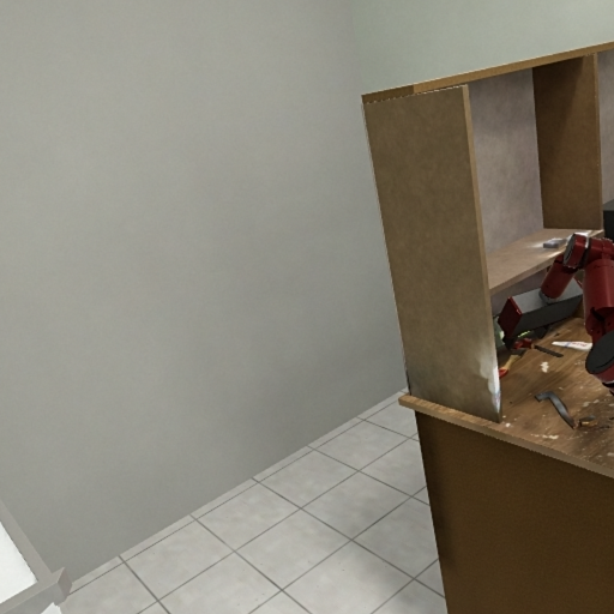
closest to lens, the surface at (230,154) or the surface at (401,381) - the surface at (230,154)
the surface at (71,301) vs the surface at (540,320) nearer - the surface at (540,320)
camera-to-surface at (161,467) distance - 2.42 m
the surface at (250,218) distance to camera - 2.54 m
depth reading for the surface at (113,548) - 2.34 m
